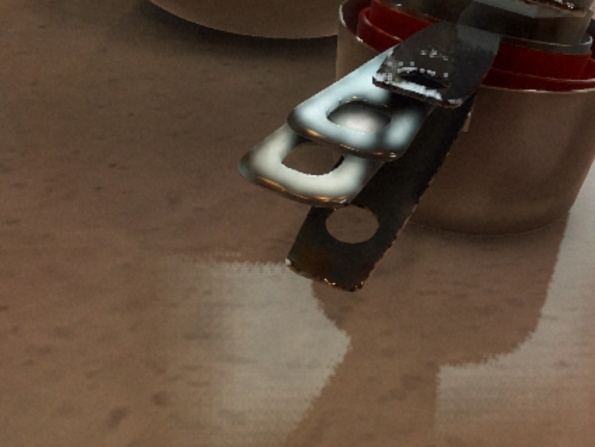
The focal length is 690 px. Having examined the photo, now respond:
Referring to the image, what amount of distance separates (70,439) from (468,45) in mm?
111

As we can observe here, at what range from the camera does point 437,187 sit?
17.8 centimetres

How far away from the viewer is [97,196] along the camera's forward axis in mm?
190

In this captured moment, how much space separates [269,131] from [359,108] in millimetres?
105

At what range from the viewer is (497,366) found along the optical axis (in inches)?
5.77

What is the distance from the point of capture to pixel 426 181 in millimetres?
128

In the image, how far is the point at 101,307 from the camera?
15.4 centimetres

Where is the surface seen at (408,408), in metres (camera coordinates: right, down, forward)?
(0.022, 0.037, 0.135)

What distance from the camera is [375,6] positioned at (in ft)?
0.619

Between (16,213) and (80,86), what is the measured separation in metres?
0.077

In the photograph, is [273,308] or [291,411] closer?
[291,411]

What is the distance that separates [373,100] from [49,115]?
134 mm

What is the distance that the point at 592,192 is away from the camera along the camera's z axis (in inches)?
8.44

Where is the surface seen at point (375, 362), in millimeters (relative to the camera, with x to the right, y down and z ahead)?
(17, 30, 145)

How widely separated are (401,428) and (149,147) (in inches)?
4.79

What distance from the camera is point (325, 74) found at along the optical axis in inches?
10.73

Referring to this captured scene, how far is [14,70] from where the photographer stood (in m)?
0.249

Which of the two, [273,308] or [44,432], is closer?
[44,432]

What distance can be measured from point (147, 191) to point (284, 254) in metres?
0.045

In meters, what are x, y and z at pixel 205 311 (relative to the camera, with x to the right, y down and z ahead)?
(-0.020, 0.020, 0.155)
